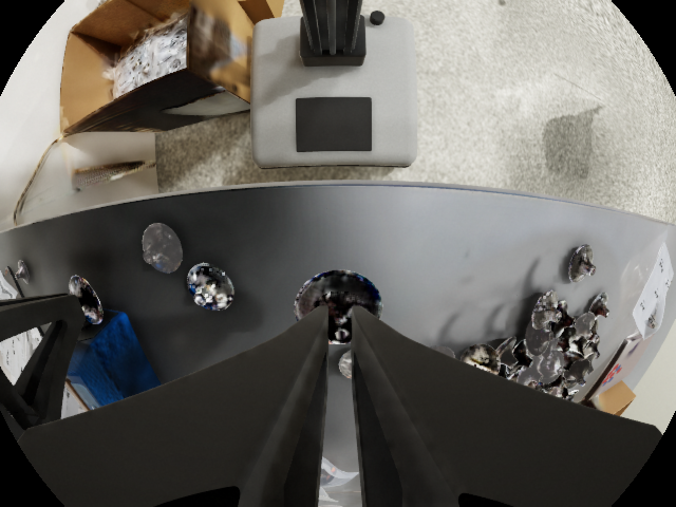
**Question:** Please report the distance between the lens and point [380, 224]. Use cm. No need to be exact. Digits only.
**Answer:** 13

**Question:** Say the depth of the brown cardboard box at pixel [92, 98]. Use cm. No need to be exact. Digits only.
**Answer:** 39

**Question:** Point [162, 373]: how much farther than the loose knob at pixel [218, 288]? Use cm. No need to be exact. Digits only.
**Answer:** 4

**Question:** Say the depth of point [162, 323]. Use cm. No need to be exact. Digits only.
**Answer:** 15

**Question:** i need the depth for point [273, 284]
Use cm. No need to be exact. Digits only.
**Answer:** 14

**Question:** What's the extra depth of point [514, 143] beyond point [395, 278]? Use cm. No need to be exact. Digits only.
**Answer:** 64

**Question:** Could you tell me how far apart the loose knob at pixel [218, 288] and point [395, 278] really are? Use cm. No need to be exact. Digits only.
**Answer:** 10

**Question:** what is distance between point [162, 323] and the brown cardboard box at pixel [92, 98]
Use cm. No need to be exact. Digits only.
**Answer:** 79

